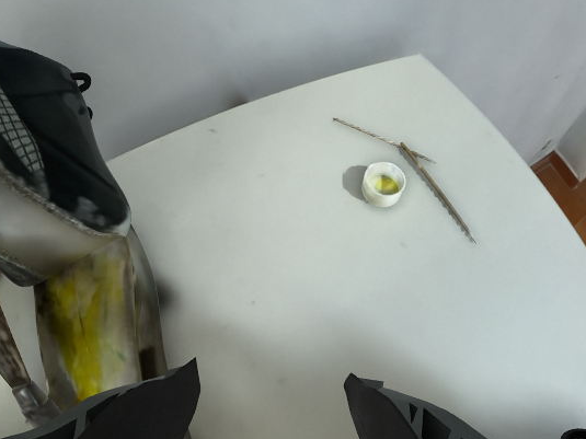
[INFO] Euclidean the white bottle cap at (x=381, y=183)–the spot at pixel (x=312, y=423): 18cm.
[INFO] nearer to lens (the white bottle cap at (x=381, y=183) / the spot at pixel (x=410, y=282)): The spot at pixel (x=410, y=282).
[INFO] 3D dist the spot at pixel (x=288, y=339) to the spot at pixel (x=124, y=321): 11cm.
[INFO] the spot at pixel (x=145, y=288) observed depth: 20cm.
